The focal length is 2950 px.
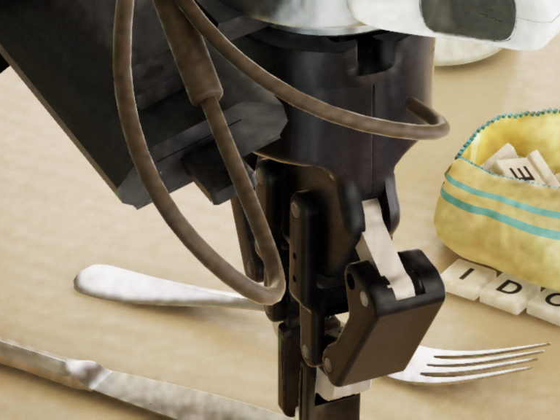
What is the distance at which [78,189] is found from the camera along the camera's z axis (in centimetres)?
131.2

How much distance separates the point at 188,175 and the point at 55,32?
0.085 m

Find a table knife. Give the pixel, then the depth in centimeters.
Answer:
(189, 409), 115.4 centimeters

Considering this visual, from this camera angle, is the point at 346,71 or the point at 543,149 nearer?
the point at 346,71

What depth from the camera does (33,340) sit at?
1204mm

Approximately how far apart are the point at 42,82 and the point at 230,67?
0.065 metres

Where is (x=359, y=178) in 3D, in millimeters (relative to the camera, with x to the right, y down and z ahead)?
(27, -11, 983)

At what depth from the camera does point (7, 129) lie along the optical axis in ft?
4.463

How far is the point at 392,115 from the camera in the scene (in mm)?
978

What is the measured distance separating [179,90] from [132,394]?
0.278m

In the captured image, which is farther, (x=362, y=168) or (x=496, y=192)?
(x=496, y=192)

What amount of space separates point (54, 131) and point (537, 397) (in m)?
0.302

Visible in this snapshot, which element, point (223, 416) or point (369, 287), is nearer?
point (369, 287)

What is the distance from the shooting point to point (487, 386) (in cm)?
117.4

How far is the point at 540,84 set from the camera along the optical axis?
1397mm

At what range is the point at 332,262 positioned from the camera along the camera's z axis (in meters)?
1.009

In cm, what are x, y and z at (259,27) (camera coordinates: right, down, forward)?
(-0.7, -5.9, 96.0)

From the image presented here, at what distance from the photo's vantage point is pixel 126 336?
120.7cm
